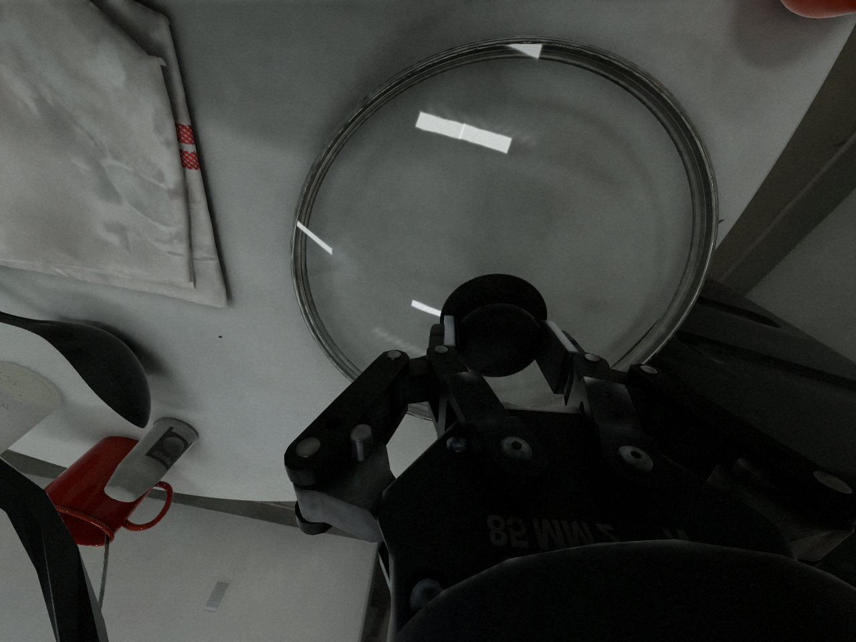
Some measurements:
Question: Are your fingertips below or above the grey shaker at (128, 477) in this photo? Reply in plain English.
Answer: The fingertips appear above the grey shaker at (128, 477) in the photo.

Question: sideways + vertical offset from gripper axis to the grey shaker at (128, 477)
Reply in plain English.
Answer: The sideways and vertical offset from the gripper's axis to the grey shaker at (128, 477) is 31.4 cm left and 17.1 cm down.

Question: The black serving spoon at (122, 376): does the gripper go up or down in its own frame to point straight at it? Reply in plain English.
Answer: For pointing at the black serving spoon at (122, 376), the required vertical shift in the tool frame is down.

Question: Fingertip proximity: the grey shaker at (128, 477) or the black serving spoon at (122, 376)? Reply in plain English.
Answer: Between the grey shaker and the black serving spoon, my fingertips are closest to the black serving spoon.

